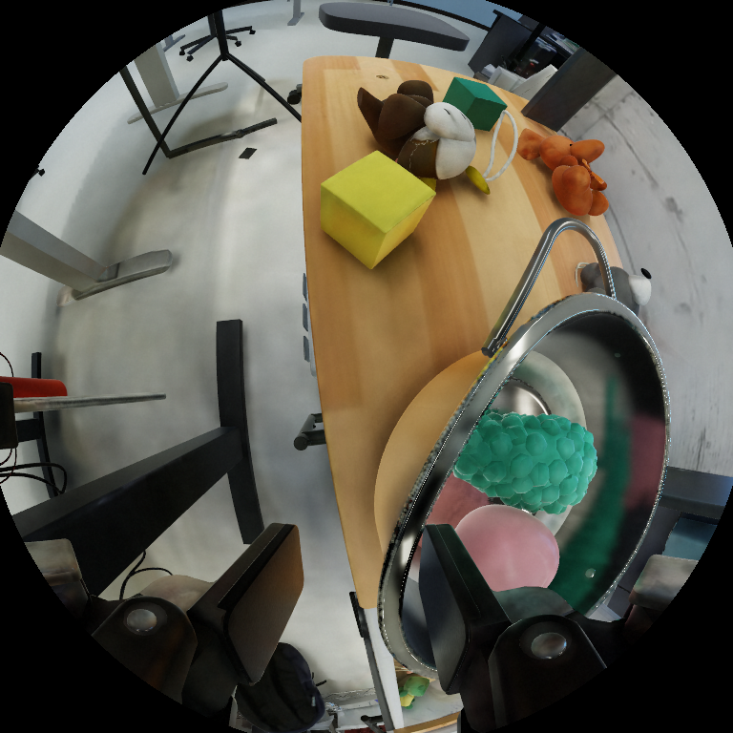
The yellow block located at x=371, y=225 has a depth from the camera of 8 cm.
As far as I can tell, the spot at x=128, y=360 is 57 cm from the camera.
The distance from the camera to the black bar handle located at x=302, y=441 is 23 cm.
The distance from the camera to the spot at x=413, y=347 is 10 cm.
From the spot at x=128, y=360 to the black bar handle located at x=302, y=441 it is 74 cm.
distance from the orange plush toy located at x=576, y=179 to the spot at x=373, y=584 is roughly 25 cm
The z-distance from the camera to the orange plush toy located at x=576, y=179 is 9 cm.
The distance between the camera and the spot at x=108, y=398 comes out to 9 cm.
